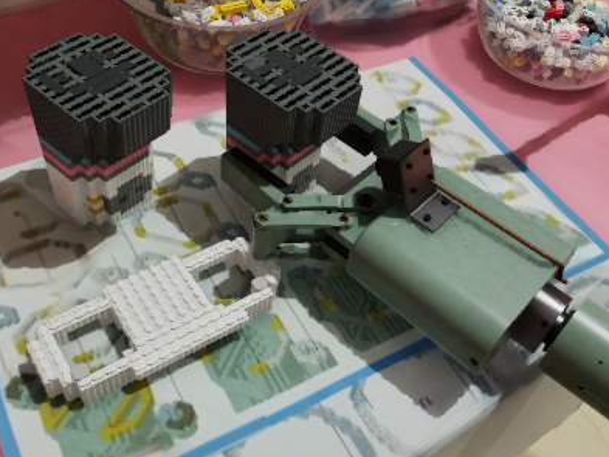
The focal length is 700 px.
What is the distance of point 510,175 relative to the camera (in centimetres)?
51.4

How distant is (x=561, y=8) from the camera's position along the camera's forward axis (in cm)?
61.3

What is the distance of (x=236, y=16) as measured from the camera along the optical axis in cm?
51.2

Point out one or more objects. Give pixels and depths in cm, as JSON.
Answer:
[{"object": "hollow toy brick structure", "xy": [279, 90], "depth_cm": 39.2}]

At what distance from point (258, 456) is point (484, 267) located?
0.153 metres

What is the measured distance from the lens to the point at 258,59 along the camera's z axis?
0.408 m

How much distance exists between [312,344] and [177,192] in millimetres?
143

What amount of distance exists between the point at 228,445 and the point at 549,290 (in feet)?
0.612

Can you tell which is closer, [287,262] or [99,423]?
[99,423]

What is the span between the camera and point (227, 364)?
1.288 ft

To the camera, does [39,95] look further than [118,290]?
No

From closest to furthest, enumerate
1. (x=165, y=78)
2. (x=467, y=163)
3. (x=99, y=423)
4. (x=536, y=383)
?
(x=99, y=423) < (x=165, y=78) < (x=536, y=383) < (x=467, y=163)

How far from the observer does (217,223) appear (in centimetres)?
45.7

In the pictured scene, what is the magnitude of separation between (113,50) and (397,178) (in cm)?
17.7

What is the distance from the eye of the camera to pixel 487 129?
545 mm

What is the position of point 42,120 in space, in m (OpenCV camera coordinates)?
(-0.145, -0.060, 0.390)

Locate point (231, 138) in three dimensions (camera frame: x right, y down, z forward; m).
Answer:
(-0.045, -0.056, 0.434)

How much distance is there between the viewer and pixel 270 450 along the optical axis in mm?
363
